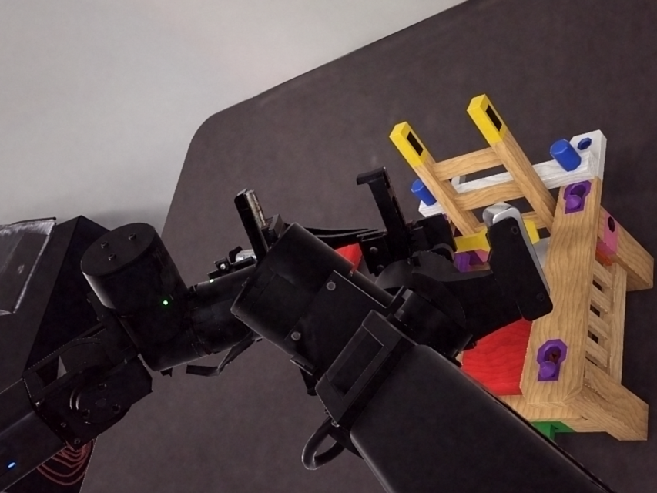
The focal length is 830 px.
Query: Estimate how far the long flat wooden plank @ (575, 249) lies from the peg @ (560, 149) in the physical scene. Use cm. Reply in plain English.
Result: ~8.4 cm
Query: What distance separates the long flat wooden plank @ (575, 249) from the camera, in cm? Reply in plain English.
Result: The depth is 65.0 cm.
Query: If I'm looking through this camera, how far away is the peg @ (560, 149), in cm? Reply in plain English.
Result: 66.8 cm from the camera.
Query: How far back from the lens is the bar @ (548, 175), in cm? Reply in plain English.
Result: It's about 69.6 cm away.
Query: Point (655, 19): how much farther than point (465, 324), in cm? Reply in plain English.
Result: by 38.5 cm
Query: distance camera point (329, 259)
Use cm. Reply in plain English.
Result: 44.1 cm.
